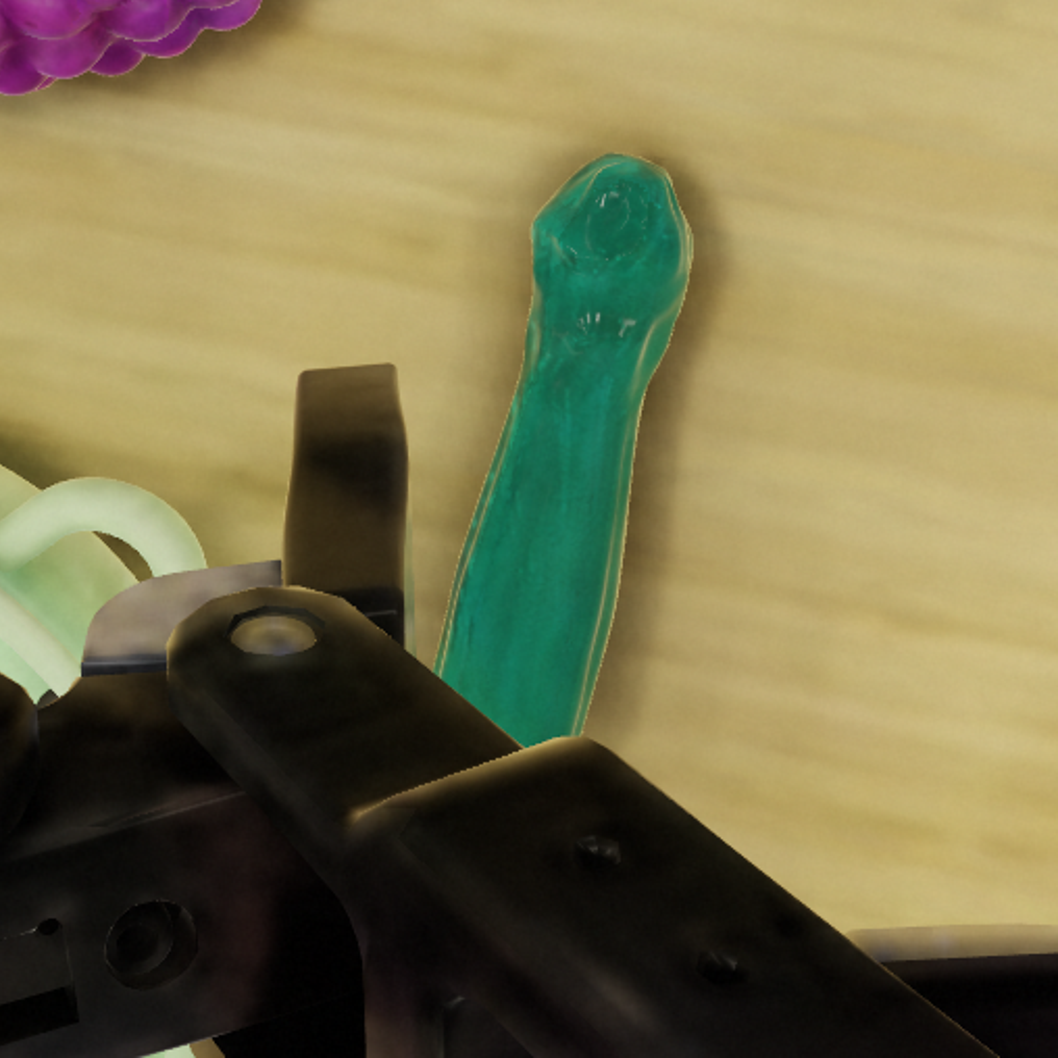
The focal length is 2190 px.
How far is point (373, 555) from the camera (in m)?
0.132
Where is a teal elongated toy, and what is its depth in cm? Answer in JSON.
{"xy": [550, 648], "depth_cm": 34.0}
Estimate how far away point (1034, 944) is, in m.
0.099
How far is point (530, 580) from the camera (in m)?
0.337
